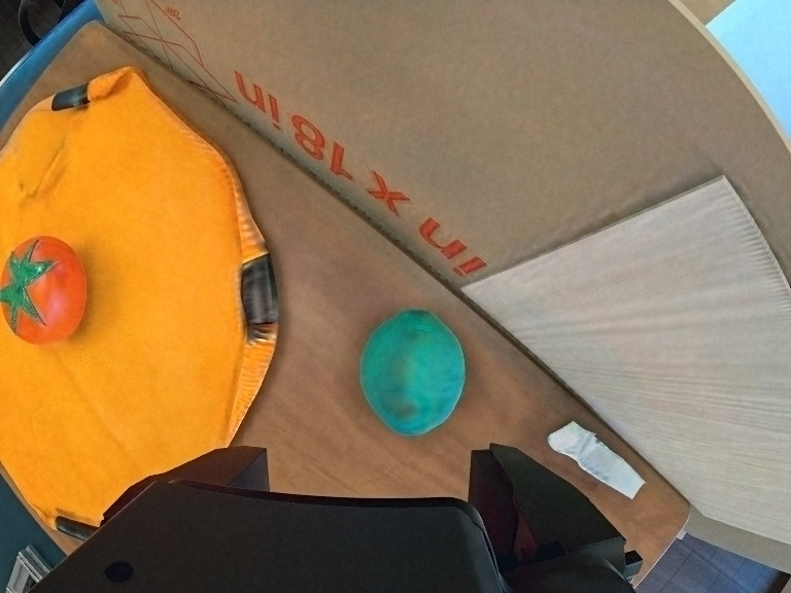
Gripper needs to go left or right to reach the spot at pixel (6, 150)?
(a) right
(b) left
(b)
Gripper needs to go left or right to reach the red tomato?
(a) right
(b) left
(b)
Gripper needs to go left or right to reach the spot at pixel (275, 50)?
(a) right
(b) left
(b)
